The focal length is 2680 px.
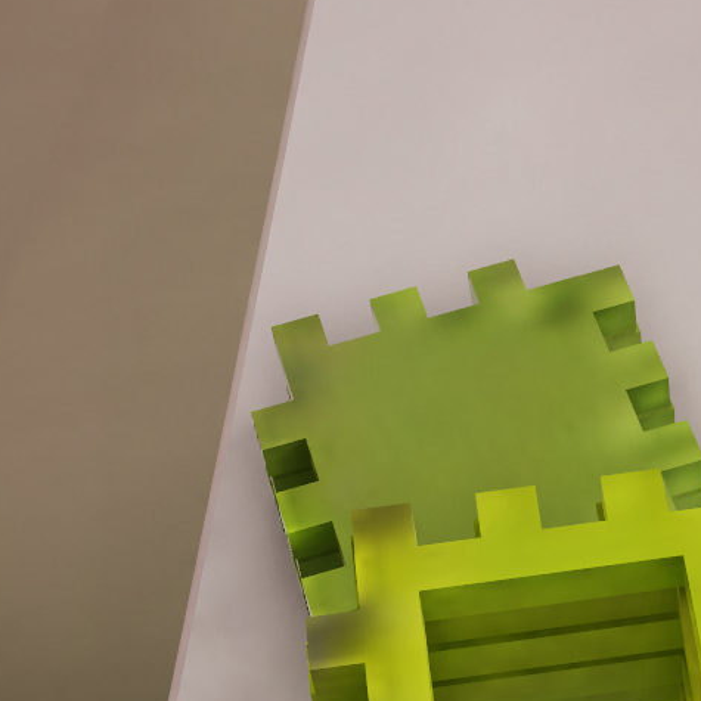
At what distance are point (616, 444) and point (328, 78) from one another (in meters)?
0.095

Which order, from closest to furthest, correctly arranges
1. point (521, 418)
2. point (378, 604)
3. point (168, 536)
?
point (378, 604) → point (521, 418) → point (168, 536)

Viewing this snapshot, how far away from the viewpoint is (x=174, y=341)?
976 millimetres

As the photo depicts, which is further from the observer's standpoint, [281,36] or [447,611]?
[281,36]

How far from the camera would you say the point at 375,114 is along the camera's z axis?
394 millimetres

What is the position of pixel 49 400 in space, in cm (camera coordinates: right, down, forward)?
(-10.8, 1.8, 96.6)

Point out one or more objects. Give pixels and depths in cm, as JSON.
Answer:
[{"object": "lime tile", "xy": [447, 697], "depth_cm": 29.1}]

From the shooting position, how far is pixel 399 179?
0.385 m

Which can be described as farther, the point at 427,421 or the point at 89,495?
the point at 89,495

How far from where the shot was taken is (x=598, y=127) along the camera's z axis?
387 mm

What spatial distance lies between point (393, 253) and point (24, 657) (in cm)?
54.8

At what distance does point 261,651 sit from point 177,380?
629 millimetres

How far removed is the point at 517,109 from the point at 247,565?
0.281 feet

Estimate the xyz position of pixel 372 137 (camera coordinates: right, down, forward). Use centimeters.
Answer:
(0.3, -3.1, 39.1)

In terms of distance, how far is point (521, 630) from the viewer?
28.5 cm

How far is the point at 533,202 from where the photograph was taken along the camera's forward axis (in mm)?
379

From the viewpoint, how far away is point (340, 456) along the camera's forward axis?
333mm

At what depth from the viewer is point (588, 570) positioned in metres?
0.275
